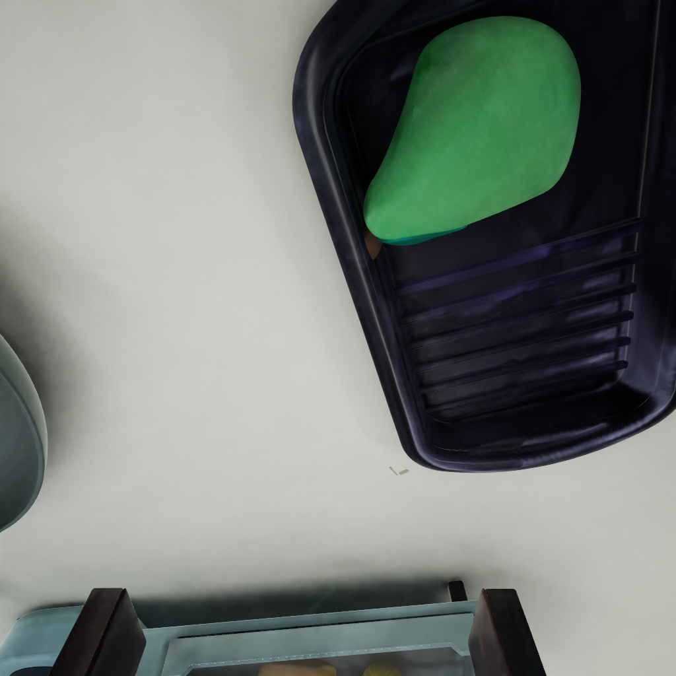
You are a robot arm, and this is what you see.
How much farther forward along the gripper's pointing direction is the green toy produce than the fingertips, in m?

Around 0.079m to go.

Find: distance between gripper tips and the point at (675, 23). [m]

Close to 0.216m.

What is the current distance between the fingertips and the point at (312, 294), in m?

approx 0.143m

